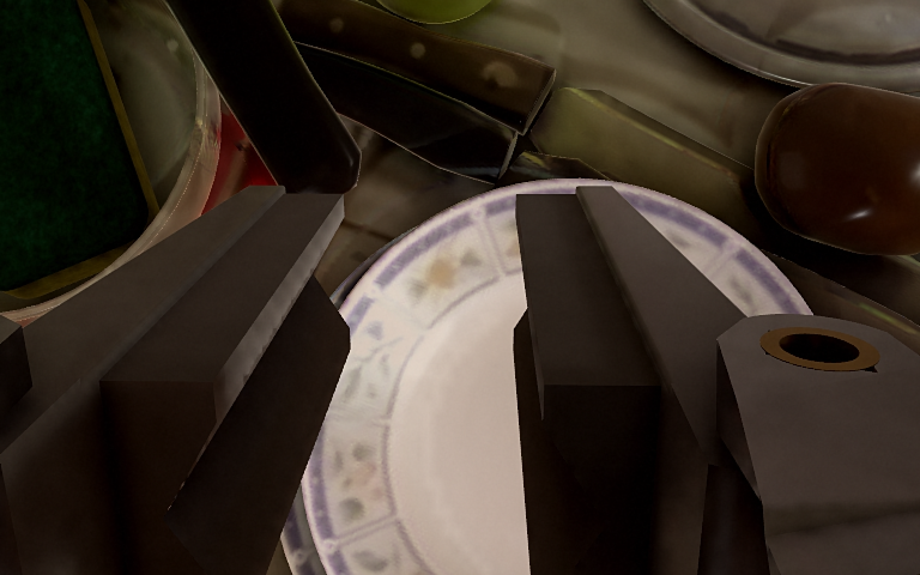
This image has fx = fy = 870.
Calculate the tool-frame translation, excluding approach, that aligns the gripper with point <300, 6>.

Move 2.8 inches left and 1.1 inches up.

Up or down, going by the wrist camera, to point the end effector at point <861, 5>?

Move the hand up.

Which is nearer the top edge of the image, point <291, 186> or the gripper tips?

Point <291, 186> is nearer the top of the image than the gripper tips.

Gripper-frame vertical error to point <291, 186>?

Move the gripper 0.9 inches down.

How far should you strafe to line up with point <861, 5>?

It comes to 6.2 inches right.

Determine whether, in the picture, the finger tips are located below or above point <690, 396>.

In the picture, the finger tips are above point <690, 396>.

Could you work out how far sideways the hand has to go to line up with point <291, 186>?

Best guess: 2.1 inches left.

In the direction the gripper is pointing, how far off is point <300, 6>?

It's 10.8 inches.

